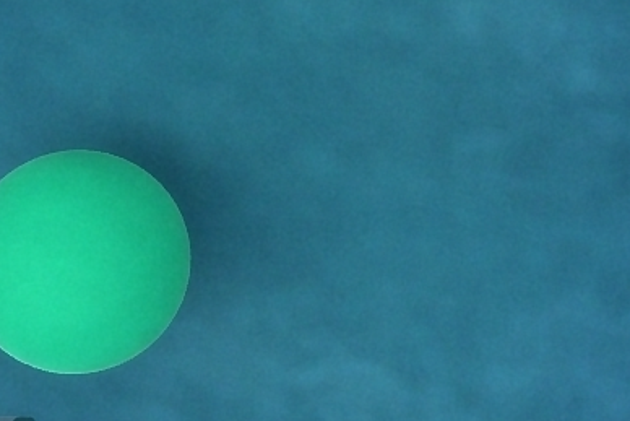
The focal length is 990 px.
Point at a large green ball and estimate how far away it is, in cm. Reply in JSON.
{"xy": [33, 264], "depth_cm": 25.1}
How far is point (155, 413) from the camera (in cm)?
32.2
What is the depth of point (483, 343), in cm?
32.2
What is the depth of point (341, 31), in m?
0.305
